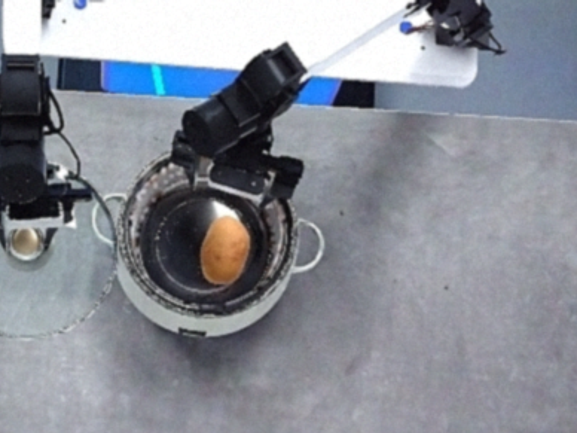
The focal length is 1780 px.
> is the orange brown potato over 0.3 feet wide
No
